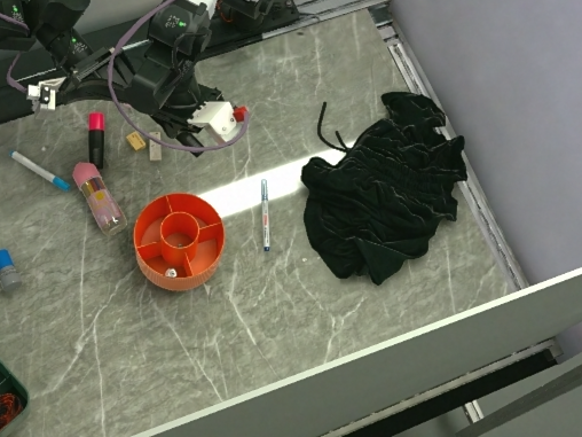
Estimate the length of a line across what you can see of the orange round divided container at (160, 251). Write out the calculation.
True size ≈ 16.1 cm
Edges: (179, 192), (179, 289)
Size in the image = 289 - 192 = 97 px
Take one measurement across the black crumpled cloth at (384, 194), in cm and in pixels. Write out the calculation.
True size ≈ 28.9 cm
Edges: (379, 119), (391, 275)
Size in the image = √((391 - 379)² + (275 - 119)²) = 156 px
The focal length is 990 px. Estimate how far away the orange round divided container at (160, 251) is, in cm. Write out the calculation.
Depth = focal length × true size / size in the image = 990 × 16.1 / 97 = 164.3 cm
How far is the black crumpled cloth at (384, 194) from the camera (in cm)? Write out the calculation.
Depth = focal length × true size / size in the image = 990 × 28.9 / 156 = 183.4 cm
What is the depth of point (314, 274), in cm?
171.8
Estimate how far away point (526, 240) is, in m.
1.74
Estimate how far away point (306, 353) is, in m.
1.66
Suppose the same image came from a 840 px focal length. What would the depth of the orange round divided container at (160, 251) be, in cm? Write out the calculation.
Depth = focal length × true size / size in the image = 840 × 16.1 / 97 = 139.4 cm
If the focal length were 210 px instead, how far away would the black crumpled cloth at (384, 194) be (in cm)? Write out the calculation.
Depth = focal length × true size / size in the image = 210 × 28.9 / 156 = 38.9 cm
